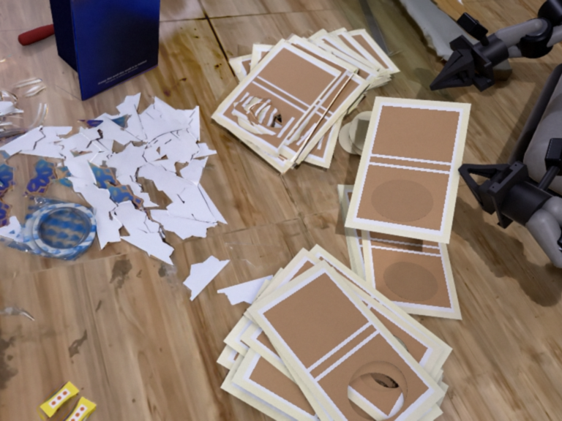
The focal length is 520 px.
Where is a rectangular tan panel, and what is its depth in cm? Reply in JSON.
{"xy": [396, 203], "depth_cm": 84.6}
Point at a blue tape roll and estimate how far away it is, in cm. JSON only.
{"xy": [66, 241], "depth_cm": 84.7}
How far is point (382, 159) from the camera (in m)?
0.888
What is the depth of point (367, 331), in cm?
78.6
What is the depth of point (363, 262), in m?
0.911
